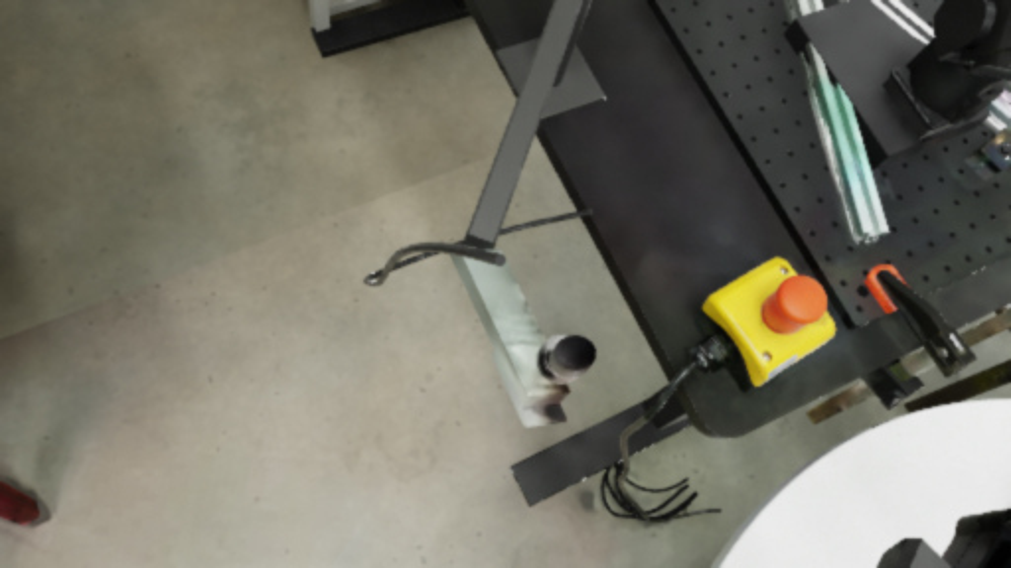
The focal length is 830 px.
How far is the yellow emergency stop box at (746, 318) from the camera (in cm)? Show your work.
Actual span ≈ 7.7 cm
Endpoints: (725, 286), (781, 370)
Span in the image = √((781 − 725)² + (370 − 286)²) = 101 px
Depth = focal length × actual span ÷ span in the image = 830 × 7.7 ÷ 101 = 63.3 cm
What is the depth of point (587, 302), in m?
1.601
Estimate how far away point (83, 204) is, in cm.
150.8
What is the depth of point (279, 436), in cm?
141.7
